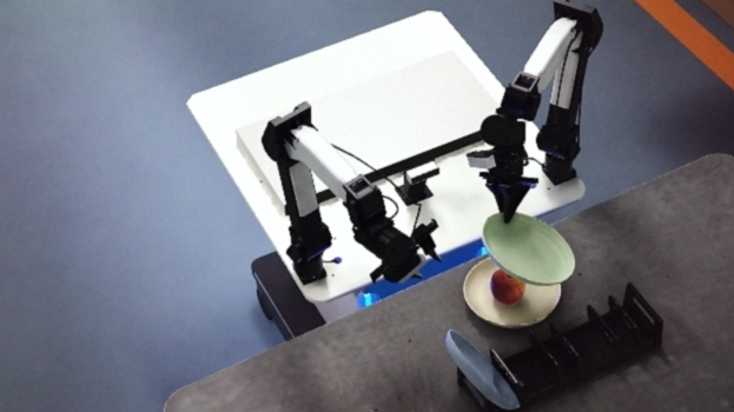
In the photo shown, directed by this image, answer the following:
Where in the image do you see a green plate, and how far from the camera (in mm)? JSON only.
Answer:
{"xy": [529, 263], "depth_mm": 3208}

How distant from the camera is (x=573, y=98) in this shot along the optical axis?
11.290 ft

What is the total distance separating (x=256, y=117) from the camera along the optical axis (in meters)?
3.80

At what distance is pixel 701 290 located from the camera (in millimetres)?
3362

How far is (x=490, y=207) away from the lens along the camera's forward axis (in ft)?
11.68

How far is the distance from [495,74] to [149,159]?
1074 mm

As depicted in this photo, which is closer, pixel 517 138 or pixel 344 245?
pixel 517 138

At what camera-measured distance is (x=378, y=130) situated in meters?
3.70

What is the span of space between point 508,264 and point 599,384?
0.972 feet

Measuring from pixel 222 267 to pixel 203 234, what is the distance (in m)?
0.14

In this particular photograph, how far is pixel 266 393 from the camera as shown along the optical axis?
3244mm

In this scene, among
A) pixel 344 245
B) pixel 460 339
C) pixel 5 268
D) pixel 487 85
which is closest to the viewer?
pixel 460 339

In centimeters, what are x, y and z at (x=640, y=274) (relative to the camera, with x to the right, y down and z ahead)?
(56.3, 14.2, 340.1)

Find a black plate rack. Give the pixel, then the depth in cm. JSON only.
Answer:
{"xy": [562, 360], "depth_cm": 324.2}

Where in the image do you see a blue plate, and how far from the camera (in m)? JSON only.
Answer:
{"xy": [488, 374], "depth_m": 3.216}

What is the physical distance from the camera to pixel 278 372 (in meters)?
3.28

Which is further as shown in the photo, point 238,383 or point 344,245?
point 344,245

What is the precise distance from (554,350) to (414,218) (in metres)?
0.47

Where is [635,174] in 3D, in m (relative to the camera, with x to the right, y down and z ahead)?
(0.759, -0.088, 4.667)

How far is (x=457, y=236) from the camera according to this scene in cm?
350.9
